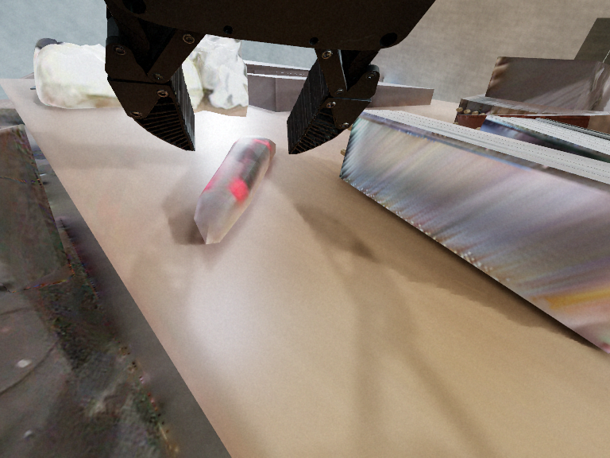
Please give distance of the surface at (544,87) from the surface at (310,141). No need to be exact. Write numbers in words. forty-six centimetres
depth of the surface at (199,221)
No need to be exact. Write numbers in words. fourteen centimetres
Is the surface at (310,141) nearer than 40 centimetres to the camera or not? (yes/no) yes
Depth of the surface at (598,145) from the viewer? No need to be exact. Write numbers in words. eighteen centimetres
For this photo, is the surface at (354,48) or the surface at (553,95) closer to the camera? the surface at (354,48)
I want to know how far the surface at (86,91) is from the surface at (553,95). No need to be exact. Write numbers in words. sixty-eight centimetres
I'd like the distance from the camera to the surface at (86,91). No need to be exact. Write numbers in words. thirty-six centimetres
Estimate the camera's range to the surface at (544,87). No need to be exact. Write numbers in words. forty-three centimetres
